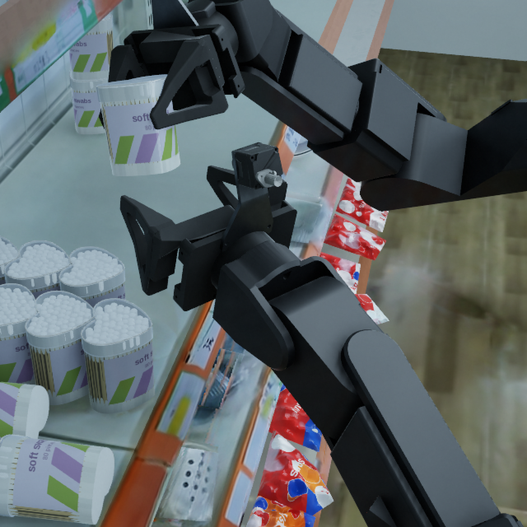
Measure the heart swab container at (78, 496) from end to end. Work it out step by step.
Physical span ≈ 7.7 cm
Edge pixels: (9, 475), (110, 487)
Span in pixels = √((110 − 9)² + (487 − 475)²) = 102 px
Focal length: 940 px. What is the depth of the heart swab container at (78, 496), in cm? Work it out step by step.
Distance = focal length × physical span / span in pixels = 940 × 7.7 / 102 = 71.0 cm
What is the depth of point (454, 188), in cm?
105.6
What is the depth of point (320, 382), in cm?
63.8
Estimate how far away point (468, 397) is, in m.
2.315
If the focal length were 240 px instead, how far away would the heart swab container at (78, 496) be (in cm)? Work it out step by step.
Distance = focal length × physical span / span in pixels = 240 × 7.7 / 102 = 18.1 cm
